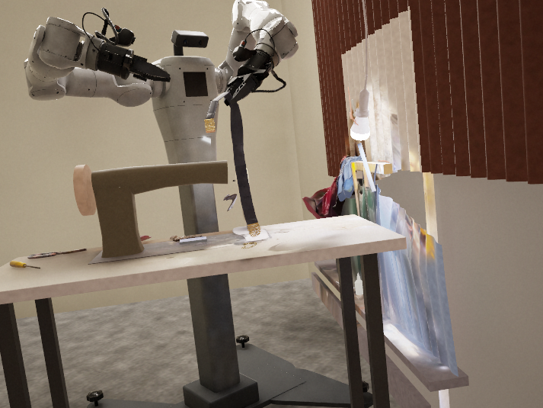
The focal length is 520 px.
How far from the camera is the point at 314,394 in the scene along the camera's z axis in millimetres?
1973

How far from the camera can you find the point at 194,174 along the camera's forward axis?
4.972 ft

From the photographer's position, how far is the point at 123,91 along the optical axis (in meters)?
1.628

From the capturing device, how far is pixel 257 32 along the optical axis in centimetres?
149.4

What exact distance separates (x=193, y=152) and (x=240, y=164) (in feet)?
1.478

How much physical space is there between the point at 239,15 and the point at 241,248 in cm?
76.9

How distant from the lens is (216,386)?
1890 millimetres

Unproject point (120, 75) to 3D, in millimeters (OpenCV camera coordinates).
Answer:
(-358, -305, 1223)

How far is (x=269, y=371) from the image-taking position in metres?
2.205

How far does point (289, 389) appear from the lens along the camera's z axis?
79.95 inches

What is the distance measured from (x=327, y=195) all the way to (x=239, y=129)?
888 mm

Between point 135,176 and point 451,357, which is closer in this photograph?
point 451,357

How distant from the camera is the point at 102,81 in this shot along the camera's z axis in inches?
62.09

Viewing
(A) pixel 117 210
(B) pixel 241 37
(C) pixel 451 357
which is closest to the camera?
(C) pixel 451 357

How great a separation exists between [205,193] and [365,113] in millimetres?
634

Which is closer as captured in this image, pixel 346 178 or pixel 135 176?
pixel 135 176

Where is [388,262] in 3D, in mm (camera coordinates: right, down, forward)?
(375, 187, 1647)
